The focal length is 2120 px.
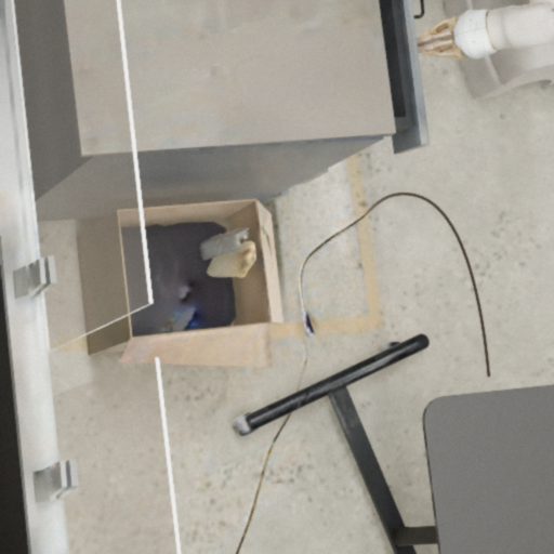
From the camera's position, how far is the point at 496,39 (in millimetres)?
4164

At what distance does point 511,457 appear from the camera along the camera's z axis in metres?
4.278

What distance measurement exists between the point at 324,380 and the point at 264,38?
1037 millimetres

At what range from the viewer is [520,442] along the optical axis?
4290 mm

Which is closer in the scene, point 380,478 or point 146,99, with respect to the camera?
point 146,99

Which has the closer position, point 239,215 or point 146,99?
point 146,99

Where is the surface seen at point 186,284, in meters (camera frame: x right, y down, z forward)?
(-0.195, 0.015, 4.580)

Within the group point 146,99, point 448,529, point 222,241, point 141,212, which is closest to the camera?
point 141,212

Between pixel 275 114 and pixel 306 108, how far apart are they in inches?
2.54

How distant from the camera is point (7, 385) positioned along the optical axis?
13.085ft

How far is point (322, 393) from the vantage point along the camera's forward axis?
4760 millimetres

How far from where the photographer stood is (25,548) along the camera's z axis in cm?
394.0

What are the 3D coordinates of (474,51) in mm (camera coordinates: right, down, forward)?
(389, -445, 4185)

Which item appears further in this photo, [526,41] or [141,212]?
[526,41]

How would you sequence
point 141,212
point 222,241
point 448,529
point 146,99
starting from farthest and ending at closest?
point 222,241 → point 448,529 → point 146,99 → point 141,212

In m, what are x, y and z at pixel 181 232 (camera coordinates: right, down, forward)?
(-0.207, -0.097, 4.593)

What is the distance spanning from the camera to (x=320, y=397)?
4764mm

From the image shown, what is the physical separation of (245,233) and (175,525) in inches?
57.80

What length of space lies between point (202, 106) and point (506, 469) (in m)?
0.981

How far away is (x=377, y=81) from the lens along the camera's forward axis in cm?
406.7

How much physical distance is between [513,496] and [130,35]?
1210mm

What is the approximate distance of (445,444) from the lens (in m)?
4.235

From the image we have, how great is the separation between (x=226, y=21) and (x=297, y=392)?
1075mm
